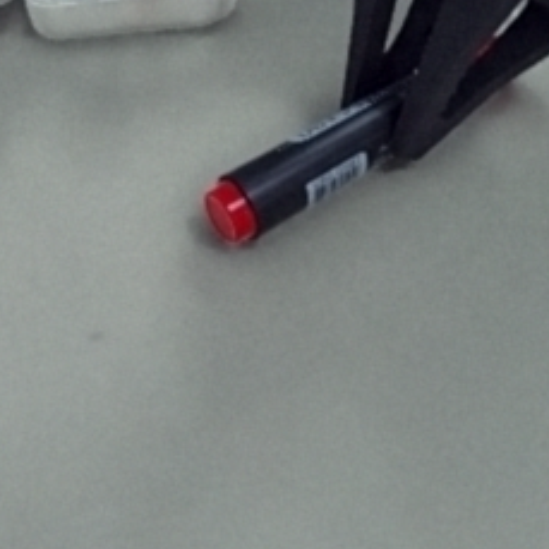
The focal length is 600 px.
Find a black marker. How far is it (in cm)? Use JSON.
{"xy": [351, 154], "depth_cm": 15.3}
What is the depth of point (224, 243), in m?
0.153
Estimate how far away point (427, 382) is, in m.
0.123
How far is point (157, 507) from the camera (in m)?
0.106
